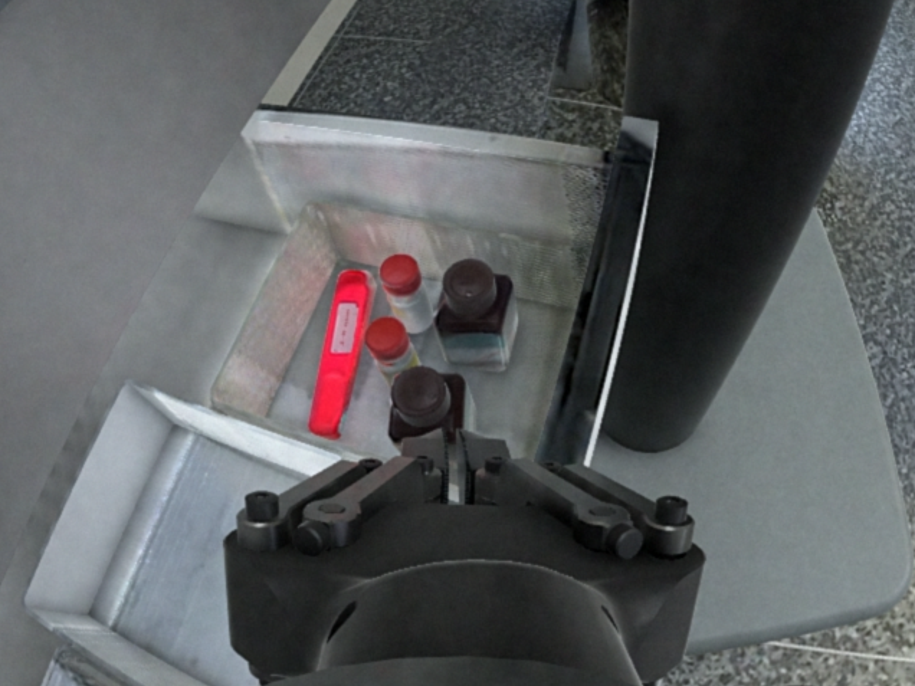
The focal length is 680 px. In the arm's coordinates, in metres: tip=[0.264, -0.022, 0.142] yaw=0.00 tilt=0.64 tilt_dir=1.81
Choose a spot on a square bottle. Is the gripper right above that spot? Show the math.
Square bottle: pixel (476, 341)
Spot straight below the gripper: (473, 490)
Offset right in the image ~ 0.000 m
Offset up in the image ~ 0.088 m
Image right, in the arm's axes = (cos(yaw), sin(yaw)) = (cos(0.00), sin(0.00)) = (1.000, 0.000)
Image up, in the arm's axes = (-sin(yaw), cos(yaw)) = (0.000, 1.000)
Move = offset right * image right + offset up * image up = 0.000 * (1.000, 0.000) + 0.088 * (0.000, 1.000) = (0.000, 0.088) m
Target = tip + move = (0.264, -0.022) + (0.000, 0.088) = (0.264, 0.066) m
Length of the move = sqrt(0.000**2 + 0.088**2) = 0.088 m
Lined up (within 0.02 m)? 0.088 >= 0.02, so no
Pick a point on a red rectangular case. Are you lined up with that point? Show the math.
Red rectangular case: pixel (338, 381)
Spot straight below the gripper: (473, 490)
Offset right in the image ~ -0.084 m
Offset up in the image ~ 0.078 m
Image right, in the arm's axes = (cos(yaw), sin(yaw)) = (cos(0.00), sin(0.00)) = (1.000, 0.000)
Image up, in the arm's axes = (-sin(yaw), cos(yaw)) = (0.000, 1.000)
Move = offset right * image right + offset up * image up = -0.084 * (1.000, 0.000) + 0.078 * (0.000, 1.000) = (-0.084, 0.078) m
Target = tip + move = (0.264, -0.022) + (-0.084, 0.078) = (0.180, 0.056) m
Length of the move = sqrt((-0.084)**2 + 0.078**2) = 0.115 m
Lined up (within 0.02 m)? 0.115 >= 0.02, so no
